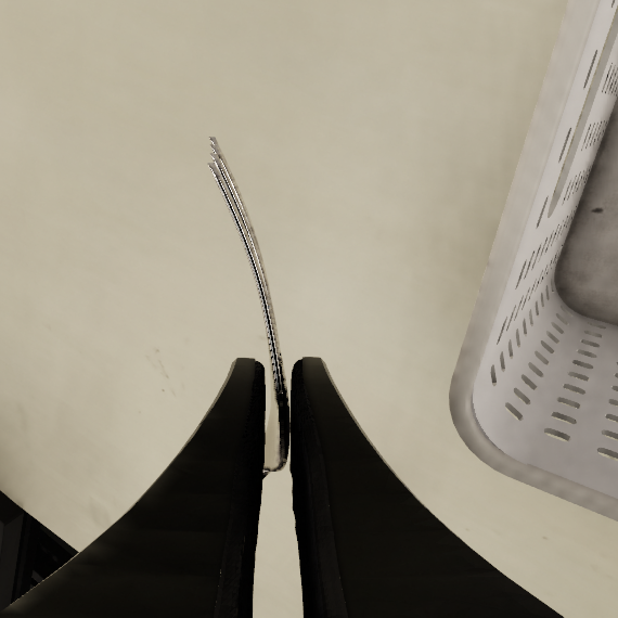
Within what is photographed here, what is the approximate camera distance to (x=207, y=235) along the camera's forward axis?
0.237m

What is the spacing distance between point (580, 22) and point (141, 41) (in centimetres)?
18.5

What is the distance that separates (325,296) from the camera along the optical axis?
0.222 meters

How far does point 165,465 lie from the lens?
0.294 meters

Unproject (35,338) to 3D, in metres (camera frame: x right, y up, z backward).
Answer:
(-0.153, -0.017, -0.309)

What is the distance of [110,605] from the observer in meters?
0.051

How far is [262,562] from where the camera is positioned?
0.283 meters

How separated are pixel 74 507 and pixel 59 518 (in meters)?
0.022

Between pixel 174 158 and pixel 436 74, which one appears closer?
pixel 436 74

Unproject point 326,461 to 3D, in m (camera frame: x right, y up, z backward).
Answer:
(0.002, -0.021, -0.079)

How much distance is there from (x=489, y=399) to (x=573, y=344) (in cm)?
5.6

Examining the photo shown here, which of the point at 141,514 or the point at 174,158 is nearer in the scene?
the point at 141,514

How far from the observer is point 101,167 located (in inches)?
9.88

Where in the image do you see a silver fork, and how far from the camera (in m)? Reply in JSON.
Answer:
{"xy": [233, 197], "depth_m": 0.091}

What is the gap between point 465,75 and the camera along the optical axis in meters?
0.178

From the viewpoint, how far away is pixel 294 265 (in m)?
0.224

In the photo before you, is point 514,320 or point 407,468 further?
point 407,468

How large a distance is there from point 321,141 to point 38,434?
10.02 inches
